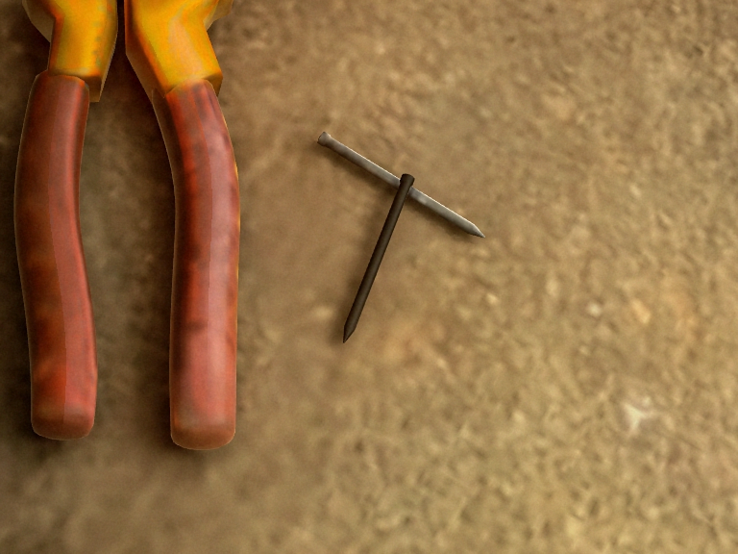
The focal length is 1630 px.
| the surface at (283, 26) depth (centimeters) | 43 |
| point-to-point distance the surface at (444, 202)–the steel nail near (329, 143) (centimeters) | 3 |
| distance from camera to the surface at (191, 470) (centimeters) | 37 |
